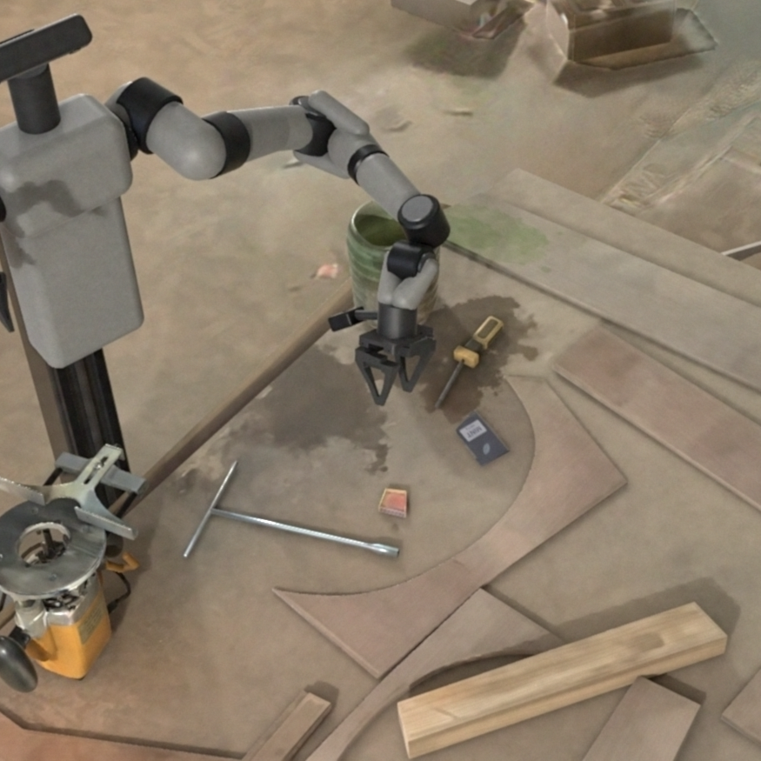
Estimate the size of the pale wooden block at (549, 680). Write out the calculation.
True size ~ 45.8 cm
Edge pixels: (401, 730), (717, 624)
Size in pixels = sqrt((717 - 401)**2 + (730 - 624)**2) = 333 px
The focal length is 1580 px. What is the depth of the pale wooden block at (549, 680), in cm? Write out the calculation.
Distance from the camera = focal length * true size / size in pixels = 1580 * 45.8 / 333 = 217.3 cm
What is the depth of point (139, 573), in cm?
231.2
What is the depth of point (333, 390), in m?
2.559
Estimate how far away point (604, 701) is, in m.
2.113
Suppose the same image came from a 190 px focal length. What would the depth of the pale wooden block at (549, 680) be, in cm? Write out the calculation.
Distance from the camera = focal length * true size / size in pixels = 190 * 45.8 / 333 = 26.1 cm
